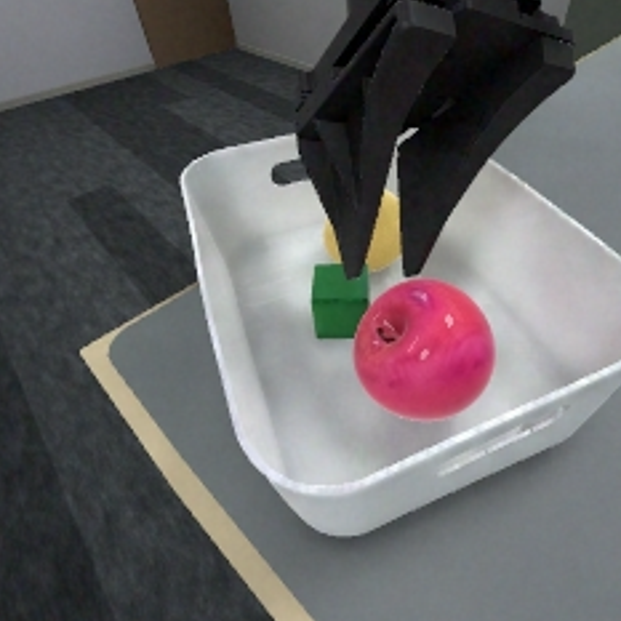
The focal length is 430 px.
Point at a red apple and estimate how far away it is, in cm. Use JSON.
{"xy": [409, 329], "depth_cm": 22.3}
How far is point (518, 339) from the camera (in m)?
0.301
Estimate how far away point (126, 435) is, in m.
1.121
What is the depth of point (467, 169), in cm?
20.1
